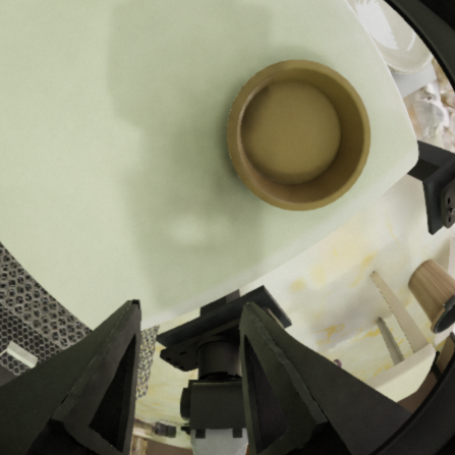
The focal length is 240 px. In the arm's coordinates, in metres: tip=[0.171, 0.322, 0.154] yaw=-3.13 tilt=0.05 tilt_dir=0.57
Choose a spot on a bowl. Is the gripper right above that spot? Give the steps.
Bowl: at (324, 149)
Spot straight below the gripper: (199, 210)
Offset right in the image: about 0.090 m
Offset up in the image: about 0.060 m
Image right, in the arm's axes = (cos(yaw), sin(yaw)) = (cos(-3.13), sin(-3.13)) = (-1.000, -0.012)
Image up, in the arm's axes = (-sin(yaw), cos(yaw)) = (0.012, -1.000)
Move = offset right * image right + offset up * image up = 0.090 * (-1.000, -0.012) + 0.060 * (0.012, -1.000) = (-0.089, -0.061) m
Target = tip + move = (0.171, 0.322) + (-0.089, -0.061) = (0.082, 0.261) m
Length of the move = sqrt((-0.089)^2 + (-0.061)^2) = 0.108 m
Lined up (within 0.02 m)? 0.108 >= 0.02, so no
